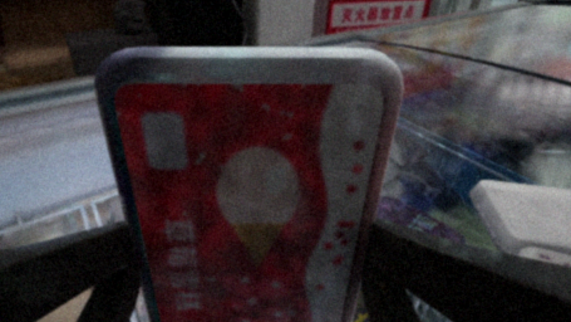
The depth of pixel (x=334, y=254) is 0.091 meters.
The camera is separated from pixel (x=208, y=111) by 0.066 meters.
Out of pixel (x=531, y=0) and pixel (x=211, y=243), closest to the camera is pixel (x=211, y=243).
